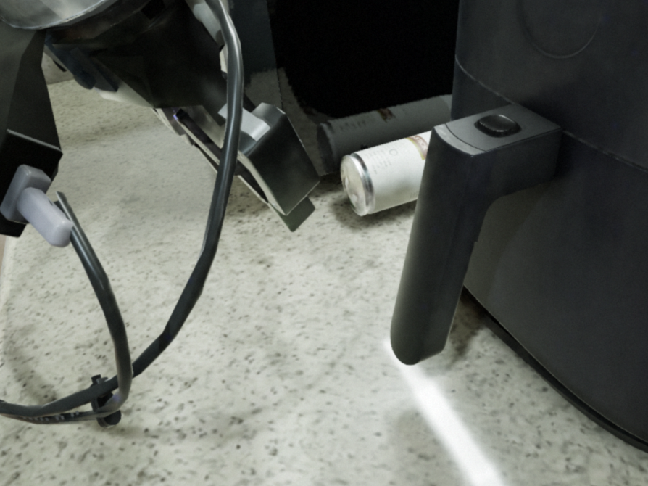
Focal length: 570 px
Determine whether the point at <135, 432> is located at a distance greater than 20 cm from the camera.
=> yep
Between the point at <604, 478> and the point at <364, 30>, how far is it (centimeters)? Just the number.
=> 34
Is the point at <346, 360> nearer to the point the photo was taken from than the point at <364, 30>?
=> yep
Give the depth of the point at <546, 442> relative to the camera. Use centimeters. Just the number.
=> 30
